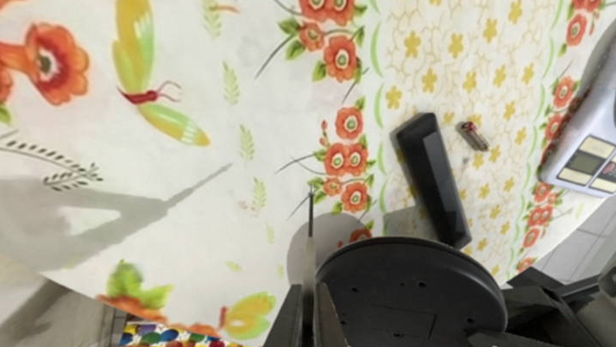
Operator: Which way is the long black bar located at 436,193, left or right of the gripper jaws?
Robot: Right.
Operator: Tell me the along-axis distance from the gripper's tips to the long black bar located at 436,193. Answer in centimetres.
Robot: 12.8 centimetres.
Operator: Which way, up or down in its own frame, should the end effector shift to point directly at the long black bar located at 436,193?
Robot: Down.
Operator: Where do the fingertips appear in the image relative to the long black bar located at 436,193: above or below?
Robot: Below.
